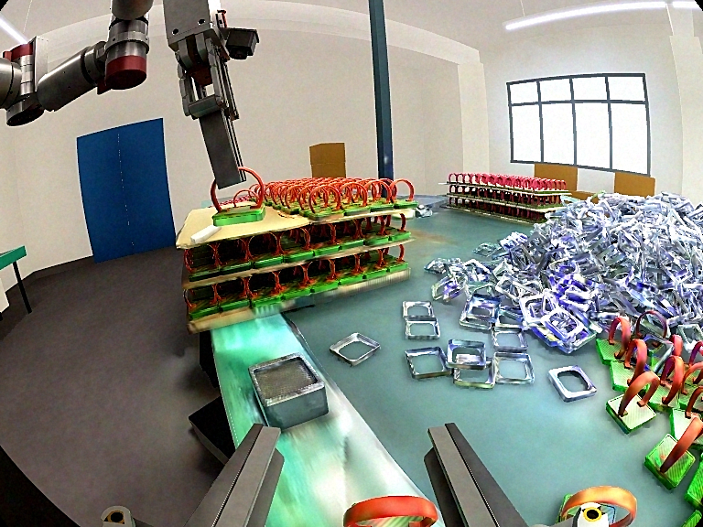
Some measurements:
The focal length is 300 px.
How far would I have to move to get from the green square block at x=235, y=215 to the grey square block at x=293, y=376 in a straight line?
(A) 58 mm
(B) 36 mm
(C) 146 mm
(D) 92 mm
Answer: C
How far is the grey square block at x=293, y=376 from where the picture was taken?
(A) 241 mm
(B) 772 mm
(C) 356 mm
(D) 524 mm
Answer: A
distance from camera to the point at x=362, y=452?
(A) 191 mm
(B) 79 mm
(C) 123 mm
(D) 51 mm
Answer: A
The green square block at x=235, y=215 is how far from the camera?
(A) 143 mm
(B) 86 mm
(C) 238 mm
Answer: C
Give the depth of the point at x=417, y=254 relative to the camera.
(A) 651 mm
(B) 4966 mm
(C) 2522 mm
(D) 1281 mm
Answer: A
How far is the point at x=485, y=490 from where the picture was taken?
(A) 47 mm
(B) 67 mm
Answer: B
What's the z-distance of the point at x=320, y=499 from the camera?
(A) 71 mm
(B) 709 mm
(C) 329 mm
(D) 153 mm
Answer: D
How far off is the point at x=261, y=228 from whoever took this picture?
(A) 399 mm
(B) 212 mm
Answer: A
